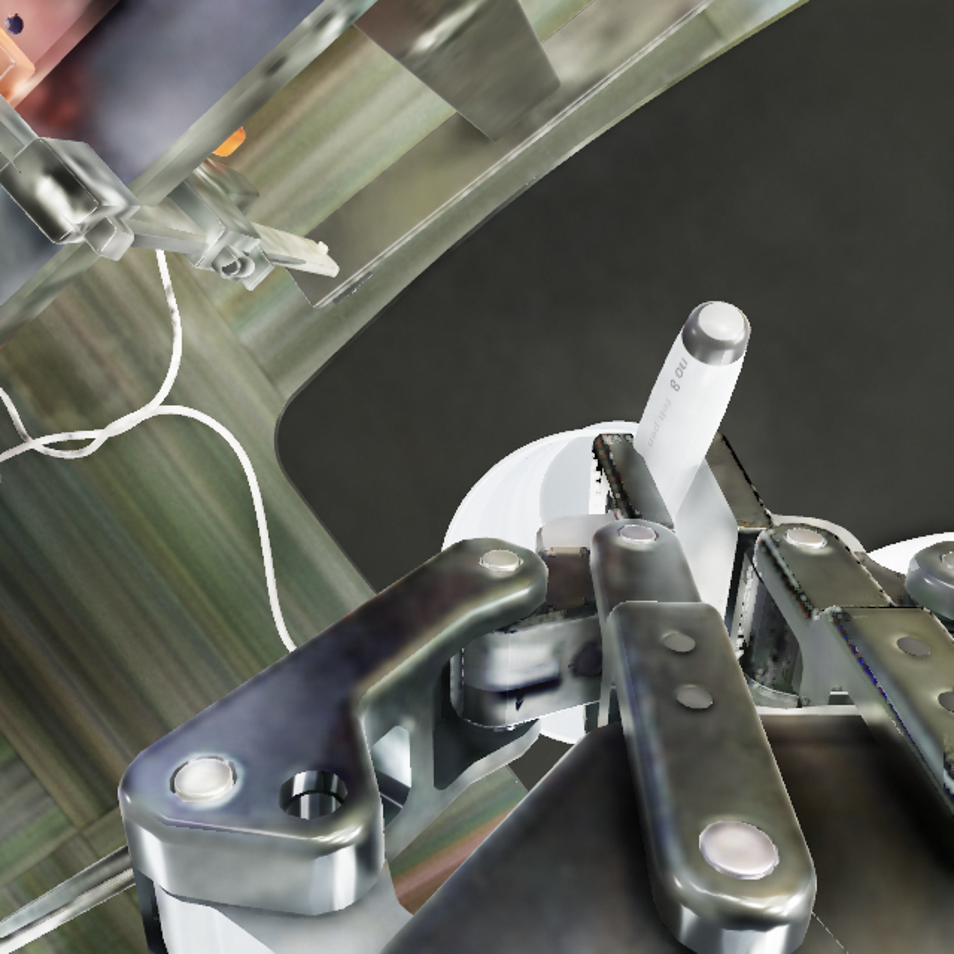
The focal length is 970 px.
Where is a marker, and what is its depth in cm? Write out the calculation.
Pixel: (662, 438)
Edges: (651, 390), (719, 420)
Size in pixels = sqrt((719 - 651)^2 + (420 - 390)^2) = 74 px
Real size ≈ 1.1 cm
Distance = focal length * real size / size in pixels = 970 * 1.1 / 74 = 14.4 cm
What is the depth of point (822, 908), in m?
0.077
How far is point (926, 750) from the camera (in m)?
0.086
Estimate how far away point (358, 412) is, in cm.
39.5
